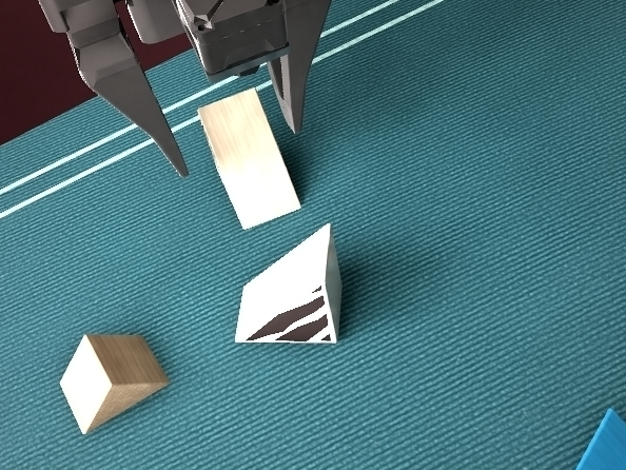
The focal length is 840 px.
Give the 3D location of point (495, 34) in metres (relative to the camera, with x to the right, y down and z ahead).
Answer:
(0.093, -0.102, 0.428)

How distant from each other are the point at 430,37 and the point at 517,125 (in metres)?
0.078

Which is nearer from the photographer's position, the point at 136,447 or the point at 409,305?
the point at 136,447

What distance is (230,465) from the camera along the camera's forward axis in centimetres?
30.2

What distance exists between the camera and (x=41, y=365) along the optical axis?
340 mm

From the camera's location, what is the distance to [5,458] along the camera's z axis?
315 mm

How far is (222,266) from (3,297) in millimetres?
98

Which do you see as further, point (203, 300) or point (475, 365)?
point (203, 300)

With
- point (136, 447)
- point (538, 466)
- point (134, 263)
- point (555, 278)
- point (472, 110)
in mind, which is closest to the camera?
point (538, 466)

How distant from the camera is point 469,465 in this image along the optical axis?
29.0cm

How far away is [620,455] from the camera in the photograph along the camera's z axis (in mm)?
265

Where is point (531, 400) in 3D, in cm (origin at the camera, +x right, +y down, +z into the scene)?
(7.8, 5.9, 30.1)

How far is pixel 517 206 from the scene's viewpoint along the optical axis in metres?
0.357

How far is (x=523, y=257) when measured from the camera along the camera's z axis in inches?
13.40

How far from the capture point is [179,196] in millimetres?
388

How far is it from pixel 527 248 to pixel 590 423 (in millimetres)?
78

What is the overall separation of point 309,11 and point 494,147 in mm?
119
